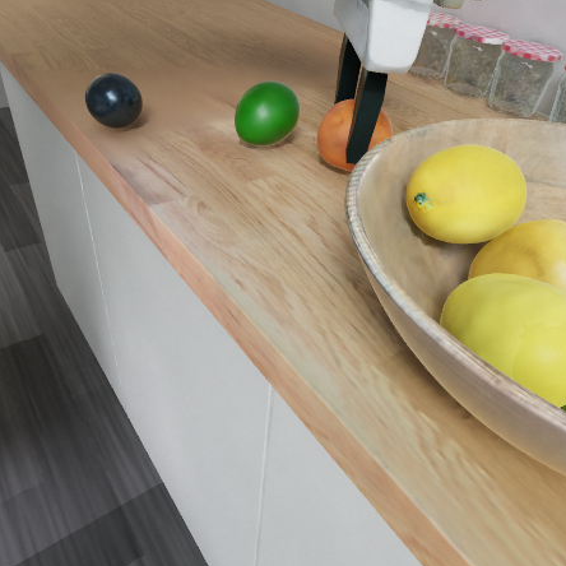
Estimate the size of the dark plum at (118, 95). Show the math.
Actual size: about 5.7 cm
Endpoints: (95, 119), (132, 82)
Size in pixels = sqrt((132 - 95)^2 + (119 - 82)^2) = 52 px
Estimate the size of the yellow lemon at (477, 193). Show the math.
Actual size: about 7.5 cm
Endpoints: (406, 193), (526, 193)
Size in pixels = 526 - 406 = 120 px
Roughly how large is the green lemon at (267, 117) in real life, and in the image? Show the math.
Actual size: about 6.7 cm
Endpoints: (267, 81), (267, 146)
Size in pixels = 146 - 81 = 65 px
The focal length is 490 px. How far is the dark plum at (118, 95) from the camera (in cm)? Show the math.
Depth = focal length * actual size / size in pixels = 490 * 5.7 / 52 = 53.7 cm
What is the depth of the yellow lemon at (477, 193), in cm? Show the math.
Depth = focal length * actual size / size in pixels = 490 * 7.5 / 120 = 30.6 cm
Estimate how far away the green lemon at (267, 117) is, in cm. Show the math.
Depth = focal length * actual size / size in pixels = 490 * 6.7 / 65 = 50.5 cm
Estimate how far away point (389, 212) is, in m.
0.315
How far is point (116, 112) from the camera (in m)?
0.517
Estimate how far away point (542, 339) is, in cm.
19.7
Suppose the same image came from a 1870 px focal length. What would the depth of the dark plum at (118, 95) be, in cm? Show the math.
Depth = focal length * actual size / size in pixels = 1870 * 5.7 / 52 = 205.0 cm
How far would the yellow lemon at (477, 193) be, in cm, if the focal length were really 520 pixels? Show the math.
Depth = focal length * actual size / size in pixels = 520 * 7.5 / 120 = 32.5 cm
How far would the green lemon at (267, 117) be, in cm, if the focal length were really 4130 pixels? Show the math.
Depth = focal length * actual size / size in pixels = 4130 * 6.7 / 65 = 425.7 cm
